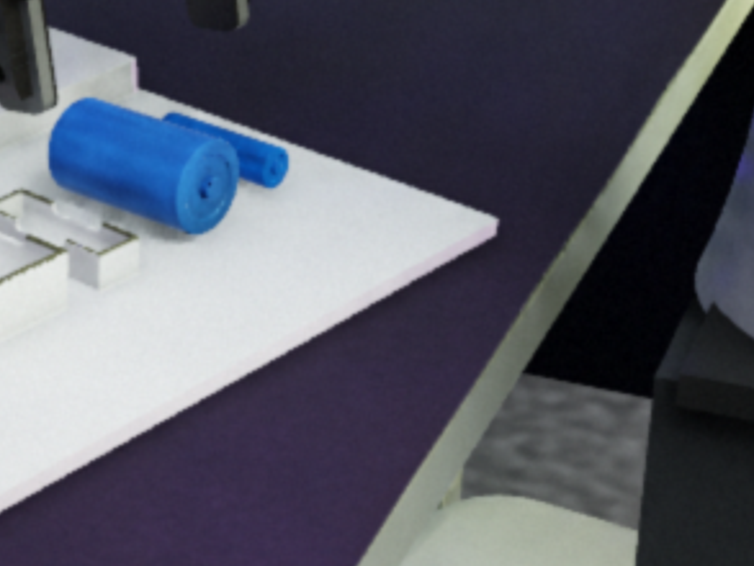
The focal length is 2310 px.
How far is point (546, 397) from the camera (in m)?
2.36
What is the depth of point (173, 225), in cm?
76.2
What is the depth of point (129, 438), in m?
0.67
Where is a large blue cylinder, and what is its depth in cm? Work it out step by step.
Position in the image: (129, 178)
Opposite edges: (51, 135), (234, 196)
Size in pixels = sqrt((234 - 51)^2 + (196 - 135)^2) = 193 px
True size: about 6.5 cm
Depth = focal length * true size / size in pixels = 2310 * 6.5 / 193 = 77.8 cm
